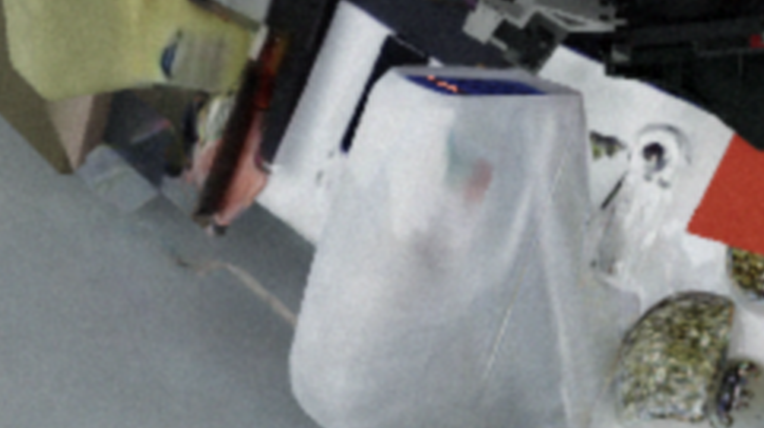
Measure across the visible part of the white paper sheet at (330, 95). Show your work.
Real size ≈ 32.2 cm
Edge pixels: (284, 221), (362, 10)
Apparent size = √((362 − 284)² + (221 − 10)²) = 225 px
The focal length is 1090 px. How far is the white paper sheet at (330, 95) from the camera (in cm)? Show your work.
Distance from the camera = focal length × real size / apparent size = 1090 × 32.2 / 225 = 156.0 cm
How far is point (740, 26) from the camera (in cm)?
57.6
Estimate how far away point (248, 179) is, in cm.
162.0
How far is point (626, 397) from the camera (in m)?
1.128
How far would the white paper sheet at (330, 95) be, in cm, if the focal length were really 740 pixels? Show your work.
Distance from the camera = focal length × real size / apparent size = 740 × 32.2 / 225 = 105.9 cm
